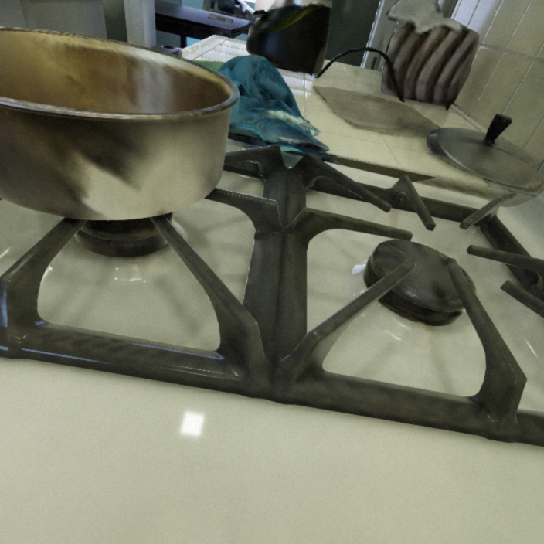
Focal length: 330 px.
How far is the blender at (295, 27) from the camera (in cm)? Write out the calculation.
Physical size ≈ 15.3 cm
Endpoints: (258, 19), (328, 35)
Size in pixels = sqrt((328 - 258)^2 + (35 - 19)^2) = 72 px
Depth = focal length * physical size / size in pixels = 330 * 15.3 / 72 = 70.1 cm
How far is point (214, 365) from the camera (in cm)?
14.8
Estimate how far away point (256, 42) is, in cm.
70.2
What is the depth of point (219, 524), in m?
0.112
